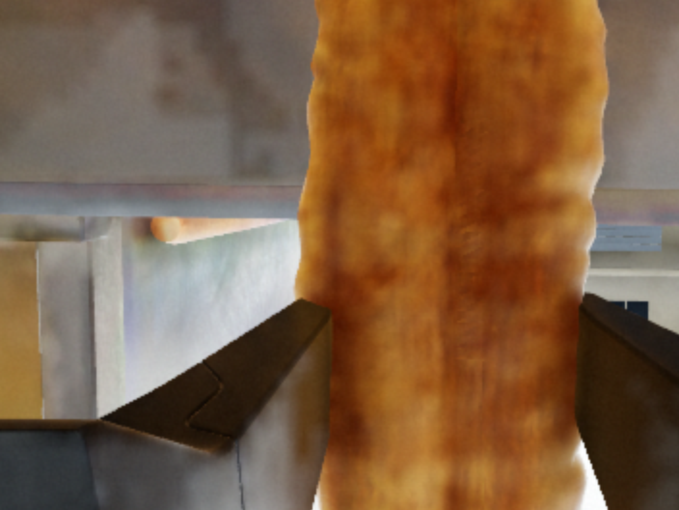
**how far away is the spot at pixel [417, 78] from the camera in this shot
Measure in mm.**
93 millimetres

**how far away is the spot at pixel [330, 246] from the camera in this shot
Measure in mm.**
97 millimetres

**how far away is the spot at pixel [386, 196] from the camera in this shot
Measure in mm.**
93 millimetres

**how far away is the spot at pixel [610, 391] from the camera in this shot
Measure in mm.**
86 millimetres

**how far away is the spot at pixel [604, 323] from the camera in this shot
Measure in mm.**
88 millimetres

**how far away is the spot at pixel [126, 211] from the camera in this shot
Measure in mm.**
239 millimetres

